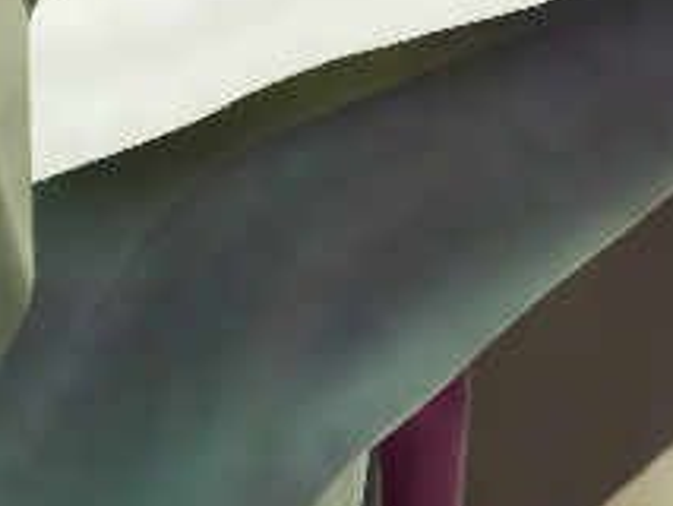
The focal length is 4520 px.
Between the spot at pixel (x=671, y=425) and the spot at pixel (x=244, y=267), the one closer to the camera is the spot at pixel (x=244, y=267).
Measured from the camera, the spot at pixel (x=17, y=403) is 0.433 meters away.
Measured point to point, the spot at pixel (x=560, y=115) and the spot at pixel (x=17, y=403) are 0.080 meters apart.
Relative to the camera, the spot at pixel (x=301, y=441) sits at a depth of 0.467 meters.
